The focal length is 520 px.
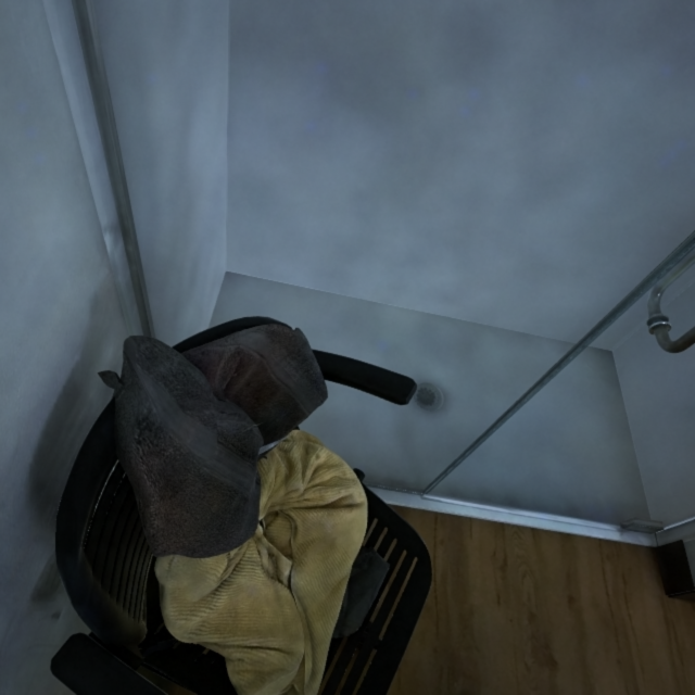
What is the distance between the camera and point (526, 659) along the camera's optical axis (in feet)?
4.58

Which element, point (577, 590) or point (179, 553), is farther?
point (577, 590)

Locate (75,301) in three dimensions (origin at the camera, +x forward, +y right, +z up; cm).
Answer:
(64.9, -34.0, 5.8)

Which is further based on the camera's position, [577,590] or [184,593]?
[577,590]

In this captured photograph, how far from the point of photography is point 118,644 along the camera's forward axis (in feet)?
2.14

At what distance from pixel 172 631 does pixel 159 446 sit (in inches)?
15.68

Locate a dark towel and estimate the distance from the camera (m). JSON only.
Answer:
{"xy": [206, 452], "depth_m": 0.665}

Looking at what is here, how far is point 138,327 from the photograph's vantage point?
0.93 metres

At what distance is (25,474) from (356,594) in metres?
0.60

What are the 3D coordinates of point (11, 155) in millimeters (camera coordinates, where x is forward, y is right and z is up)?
(457, -296, 169)

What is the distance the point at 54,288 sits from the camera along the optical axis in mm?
587

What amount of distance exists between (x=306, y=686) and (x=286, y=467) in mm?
346

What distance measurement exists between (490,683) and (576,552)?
1.560 ft

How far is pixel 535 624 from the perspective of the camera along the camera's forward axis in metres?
1.45

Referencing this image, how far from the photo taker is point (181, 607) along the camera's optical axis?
817 mm

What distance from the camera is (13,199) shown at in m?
0.47

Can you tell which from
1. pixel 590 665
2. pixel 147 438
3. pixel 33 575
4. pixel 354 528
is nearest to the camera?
pixel 147 438

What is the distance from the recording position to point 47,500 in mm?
682
